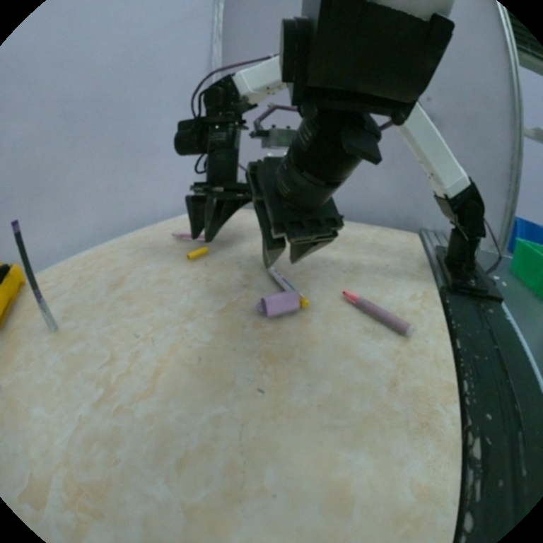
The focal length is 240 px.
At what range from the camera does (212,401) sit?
16.2cm

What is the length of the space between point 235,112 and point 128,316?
0.370 m

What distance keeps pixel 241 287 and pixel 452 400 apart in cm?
27.5

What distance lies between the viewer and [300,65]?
0.094 m

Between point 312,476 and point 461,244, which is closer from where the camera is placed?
point 312,476

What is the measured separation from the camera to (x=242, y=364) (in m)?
0.199

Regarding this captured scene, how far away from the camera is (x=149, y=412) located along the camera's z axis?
5.74 inches

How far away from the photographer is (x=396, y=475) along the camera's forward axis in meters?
0.100

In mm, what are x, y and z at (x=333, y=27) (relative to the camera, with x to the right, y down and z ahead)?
(27, -105, 65)

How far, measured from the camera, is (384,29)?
6.0cm

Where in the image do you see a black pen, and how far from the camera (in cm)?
(28, 272), 17.6 cm

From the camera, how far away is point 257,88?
31.0 cm

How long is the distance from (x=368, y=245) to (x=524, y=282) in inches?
15.58

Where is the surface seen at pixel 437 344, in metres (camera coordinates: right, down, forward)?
(0.174, 0.077, 0.207)

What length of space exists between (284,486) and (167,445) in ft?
0.265

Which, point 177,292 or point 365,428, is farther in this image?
point 177,292

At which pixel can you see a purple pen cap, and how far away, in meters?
(273, 307), 0.253 meters

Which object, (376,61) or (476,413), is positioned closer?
(376,61)

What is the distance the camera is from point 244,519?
8.3 centimetres
